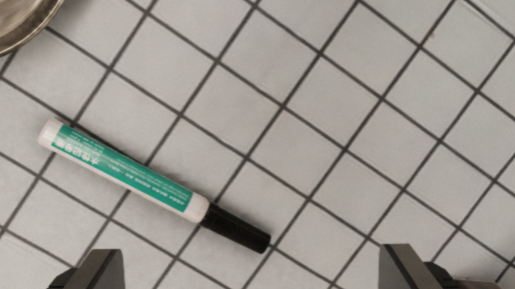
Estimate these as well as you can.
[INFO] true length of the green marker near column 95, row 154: 10 cm.
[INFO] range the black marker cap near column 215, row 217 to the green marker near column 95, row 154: 8 cm.
